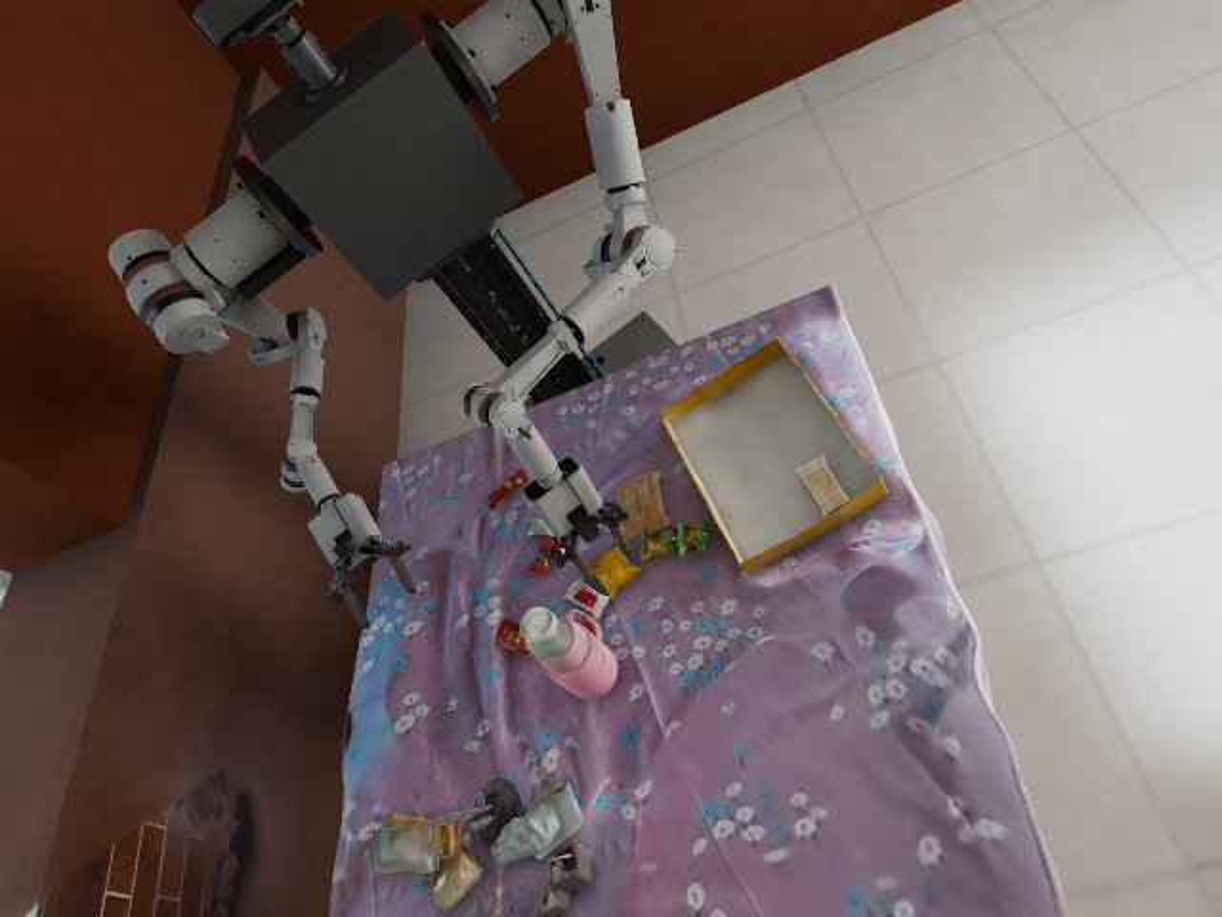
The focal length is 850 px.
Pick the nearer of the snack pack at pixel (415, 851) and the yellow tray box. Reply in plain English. Of the two, the snack pack at pixel (415, 851) and the yellow tray box, the one nearest the camera is the snack pack.
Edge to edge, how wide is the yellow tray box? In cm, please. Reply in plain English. The true width of the yellow tray box is 23.0 cm.
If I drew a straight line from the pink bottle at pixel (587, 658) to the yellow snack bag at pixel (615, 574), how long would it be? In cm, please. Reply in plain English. From the pink bottle at pixel (587, 658) to the yellow snack bag at pixel (615, 574) it is 18.1 cm.
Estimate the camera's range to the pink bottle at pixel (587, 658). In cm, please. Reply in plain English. Along the camera's viewing axis, the pink bottle at pixel (587, 658) is 111.7 cm out.
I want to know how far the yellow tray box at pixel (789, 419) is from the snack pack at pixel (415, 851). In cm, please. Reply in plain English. The yellow tray box at pixel (789, 419) and the snack pack at pixel (415, 851) are 80.1 cm apart.
